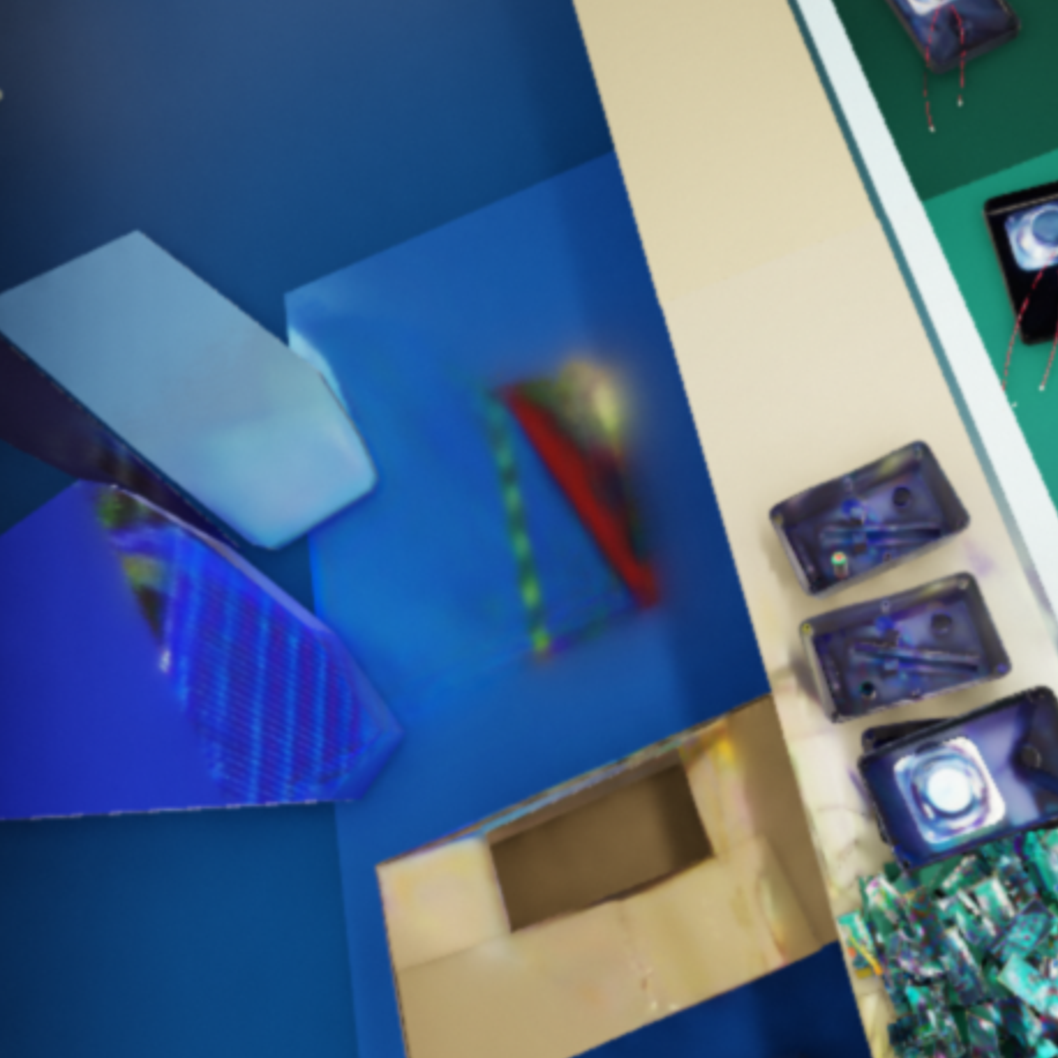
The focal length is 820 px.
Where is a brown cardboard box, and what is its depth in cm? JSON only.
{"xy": [698, 830], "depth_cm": 185.3}
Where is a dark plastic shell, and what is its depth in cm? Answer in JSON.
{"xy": [860, 673], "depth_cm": 113.0}
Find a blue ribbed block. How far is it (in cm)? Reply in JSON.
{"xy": [289, 733], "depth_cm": 209.5}
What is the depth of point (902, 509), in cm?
117.4
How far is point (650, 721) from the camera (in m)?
1.957
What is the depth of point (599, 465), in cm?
218.2
